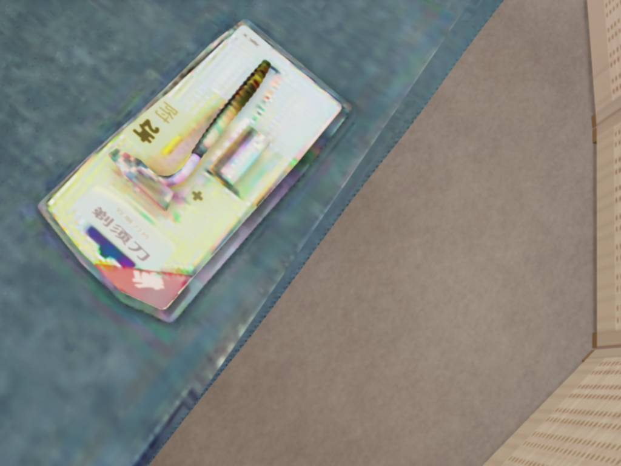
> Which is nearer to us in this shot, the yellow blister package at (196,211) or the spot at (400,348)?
the yellow blister package at (196,211)
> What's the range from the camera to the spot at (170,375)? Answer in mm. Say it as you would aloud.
three hundred forty-nine millimetres
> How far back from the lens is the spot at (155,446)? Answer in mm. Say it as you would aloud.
three hundred forty millimetres
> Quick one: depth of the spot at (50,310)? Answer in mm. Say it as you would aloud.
three hundred forty-eight millimetres
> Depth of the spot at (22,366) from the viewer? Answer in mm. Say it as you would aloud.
three hundred thirty-eight millimetres
